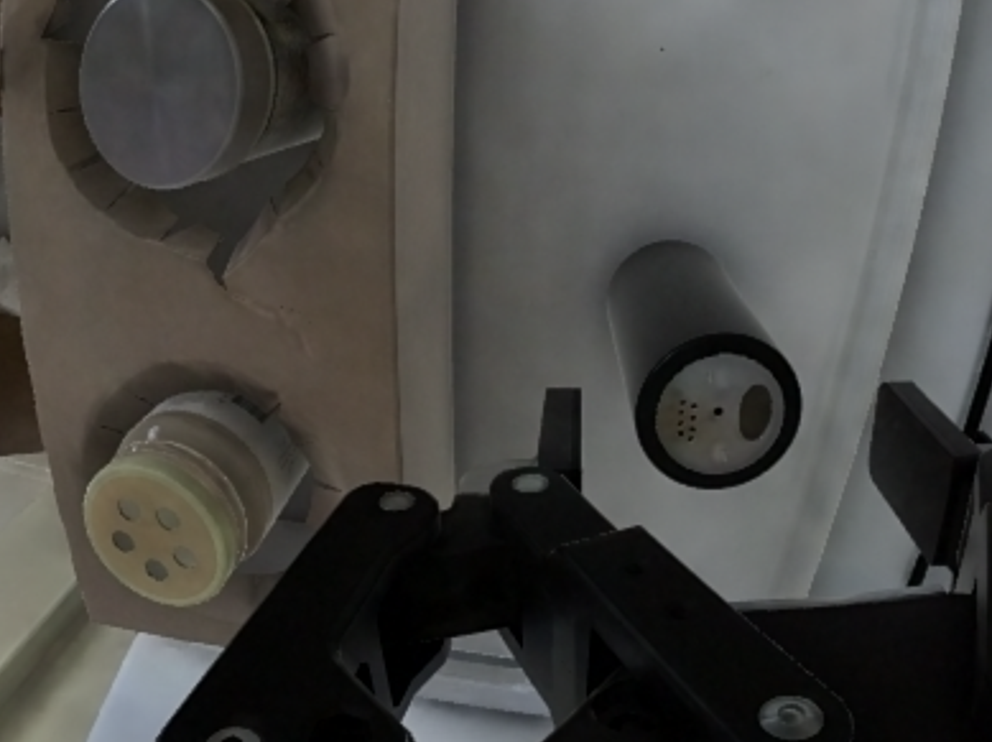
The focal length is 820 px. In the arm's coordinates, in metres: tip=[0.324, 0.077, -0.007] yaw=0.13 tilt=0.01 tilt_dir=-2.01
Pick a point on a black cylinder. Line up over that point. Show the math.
Black cylinder: pixel (710, 393)
Going straight down, the gripper lands at: (719, 400)
Offset right in the picture ≈ -0.002 m
Offset up in the picture ≈ 0.001 m
Picture right, in the arm's axes = (cos(yaw), sin(yaw)) = (cos(0.13), sin(0.13)) = (0.992, 0.130)
Picture up, in the arm's axes = (-sin(yaw), cos(yaw)) = (-0.130, 0.992)
Move = offset right × picture right + offset up × picture up = -0.002 × (0.992, 0.130) + 0.001 × (-0.130, 0.992) = (-0.002, 0.001) m
Goal = tip + move = (0.324, 0.077) + (-0.002, 0.001) = (0.322, 0.078) m
Length of the move = √((-0.002)² + 0.001²) = 0.002 m
Lined up before moving (within 0.02 m)? 0.002 < 0.02, so yes
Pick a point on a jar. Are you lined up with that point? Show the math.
Jar: pixel (274, 467)
Going straight down, the gripper lands at: (719, 400)
Offset right in the picture ≈ -0.109 m
Offset up in the picture ≈ -0.028 m
Picture right, in the arm's axes = (cos(yaw), sin(yaw)) = (cos(0.13), sin(0.13)) = (0.992, 0.130)
Picture up, in the arm's axes = (-sin(yaw), cos(yaw)) = (-0.130, 0.992)
Move = offset right × picture right + offset up × picture up = -0.109 × (0.992, 0.130) + (-0.028) × (-0.130, 0.992) = (-0.104, -0.042) m
Goal = tip + move = (0.324, 0.077) + (-0.104, -0.042) = (0.220, 0.035) m
Length of the move = √((-0.104)² + (-0.042)²) = 0.112 m
Lined up (within 0.02 m)? 0.112 ≥ 0.02, so no
